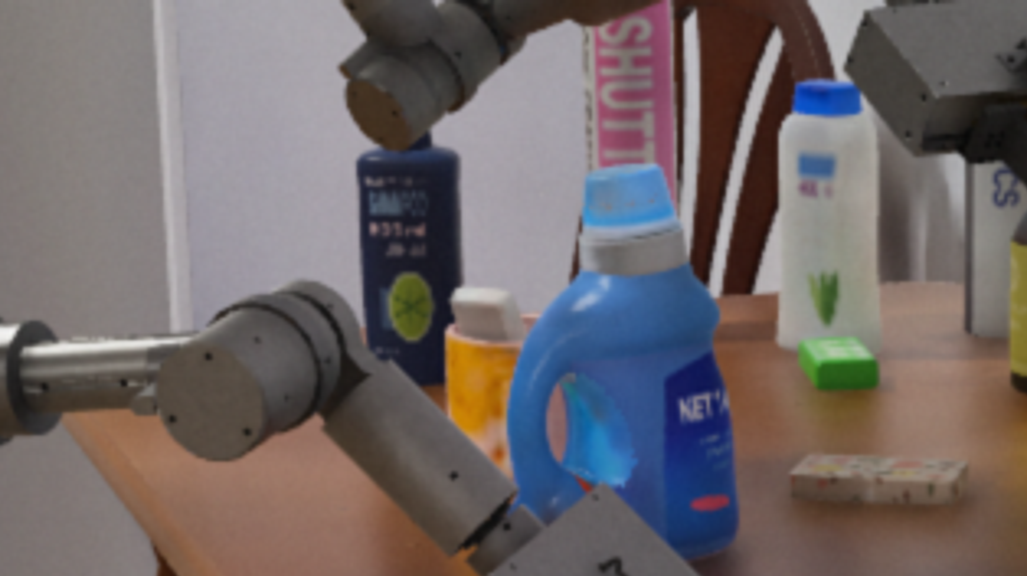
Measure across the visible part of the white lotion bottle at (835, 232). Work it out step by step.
Real size ≈ 7.6 cm
Edges: (779, 232), (876, 232)
Size in the image = 876 − 779 = 97 px
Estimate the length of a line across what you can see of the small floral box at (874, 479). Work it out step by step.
Real size ≈ 11.5 cm
Edges: (792, 476), (967, 483)
Size in the image = √((967 − 792)² + (483 − 476)²) = 175 px
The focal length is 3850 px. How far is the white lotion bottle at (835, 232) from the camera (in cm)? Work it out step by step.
Distance from the camera = focal length × real size / size in the image = 3850 × 7.6 / 97 = 301.6 cm
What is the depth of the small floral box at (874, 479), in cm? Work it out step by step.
Distance from the camera = focal length × real size / size in the image = 3850 × 11.5 / 175 = 253.0 cm
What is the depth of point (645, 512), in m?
2.35
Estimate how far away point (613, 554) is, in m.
1.70
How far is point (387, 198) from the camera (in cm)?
285.8
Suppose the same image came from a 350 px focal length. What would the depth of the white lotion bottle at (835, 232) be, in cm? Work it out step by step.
Distance from the camera = focal length × real size / size in the image = 350 × 7.6 / 97 = 27.4 cm
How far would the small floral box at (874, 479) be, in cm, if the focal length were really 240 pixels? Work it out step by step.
Distance from the camera = focal length × real size / size in the image = 240 × 11.5 / 175 = 15.8 cm
